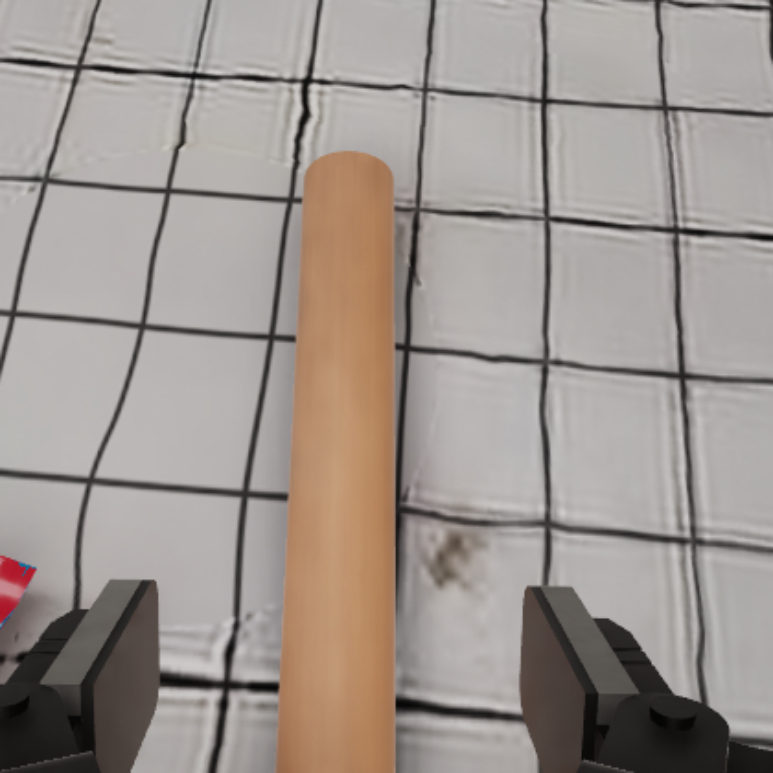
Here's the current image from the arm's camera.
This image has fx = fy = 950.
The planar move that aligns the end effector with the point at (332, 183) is 3 mm to the left and 76 mm up.
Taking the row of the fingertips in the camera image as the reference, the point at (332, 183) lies above it.
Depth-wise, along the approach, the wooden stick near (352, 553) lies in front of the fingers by 66 mm.
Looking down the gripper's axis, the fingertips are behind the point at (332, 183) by 126 mm.
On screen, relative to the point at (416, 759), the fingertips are higher.
